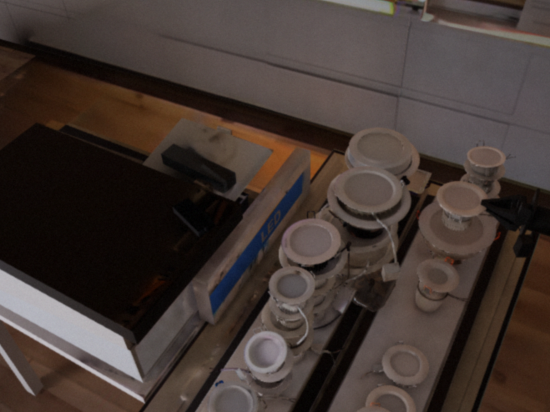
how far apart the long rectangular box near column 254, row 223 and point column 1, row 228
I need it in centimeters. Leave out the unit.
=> 57
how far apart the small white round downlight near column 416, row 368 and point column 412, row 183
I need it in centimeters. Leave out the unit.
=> 64
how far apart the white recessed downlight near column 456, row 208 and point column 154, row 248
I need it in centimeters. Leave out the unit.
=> 64
